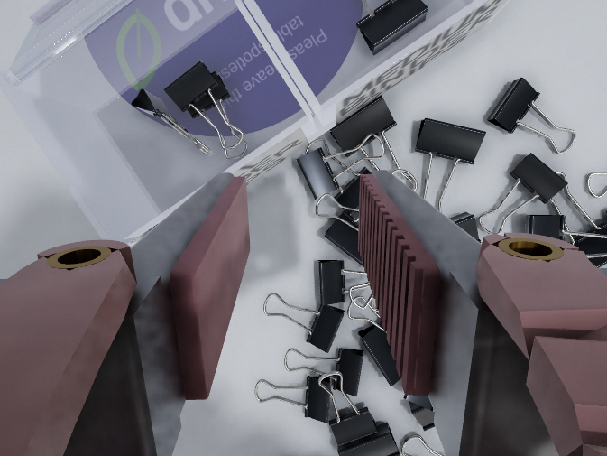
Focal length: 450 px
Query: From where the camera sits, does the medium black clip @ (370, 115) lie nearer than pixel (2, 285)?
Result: No
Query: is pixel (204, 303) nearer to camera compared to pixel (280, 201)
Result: Yes
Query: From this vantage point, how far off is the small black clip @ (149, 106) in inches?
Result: Roughly 7.6 inches
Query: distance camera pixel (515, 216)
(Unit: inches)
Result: Roughly 7.6 inches
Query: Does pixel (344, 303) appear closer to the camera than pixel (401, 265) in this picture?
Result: No
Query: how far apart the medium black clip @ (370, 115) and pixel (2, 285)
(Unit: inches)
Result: Roughly 6.5 inches
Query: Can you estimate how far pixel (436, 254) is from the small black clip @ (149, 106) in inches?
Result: Roughly 6.6 inches
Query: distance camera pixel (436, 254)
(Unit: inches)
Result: Roughly 2.3 inches
